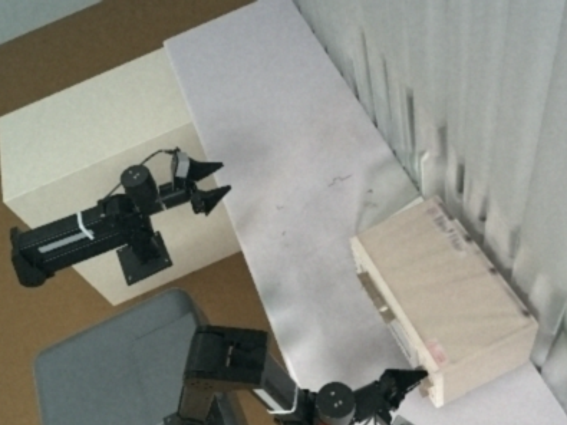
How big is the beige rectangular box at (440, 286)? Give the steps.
True size ≈ 38.5 cm
Edge pixels: (400, 212), (490, 380)
Size in the image = √((490 - 400)² + (380 - 212)²) = 191 px
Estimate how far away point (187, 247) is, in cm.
226.8
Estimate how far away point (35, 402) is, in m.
2.24
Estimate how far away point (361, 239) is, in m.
1.16
